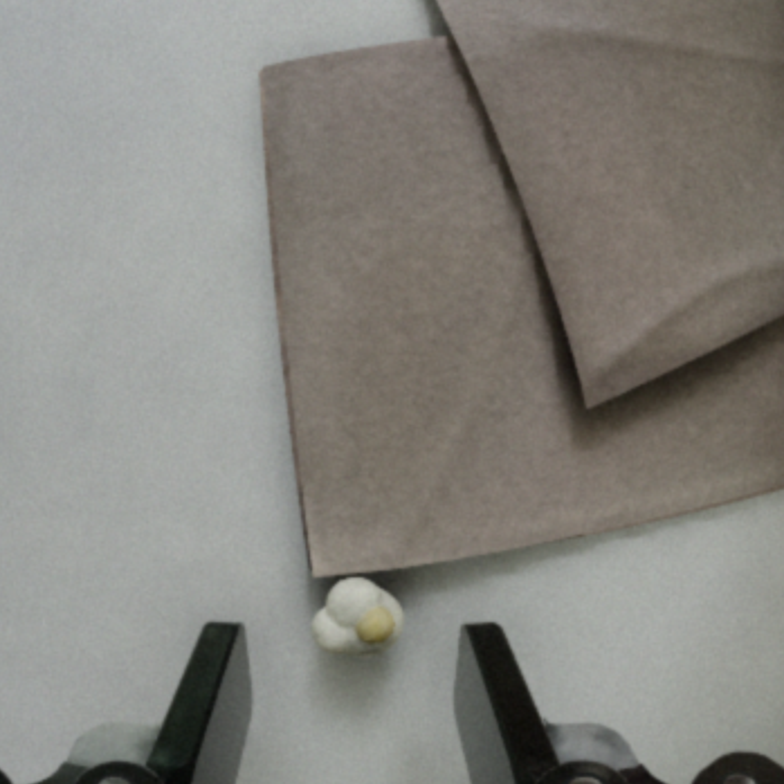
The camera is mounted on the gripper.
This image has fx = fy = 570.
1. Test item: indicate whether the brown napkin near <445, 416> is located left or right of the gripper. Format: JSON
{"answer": "right"}
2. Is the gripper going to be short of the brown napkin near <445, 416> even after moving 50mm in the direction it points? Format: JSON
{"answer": false}
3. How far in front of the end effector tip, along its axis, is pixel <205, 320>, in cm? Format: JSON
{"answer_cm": 2.3}
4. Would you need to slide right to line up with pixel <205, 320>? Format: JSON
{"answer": false}
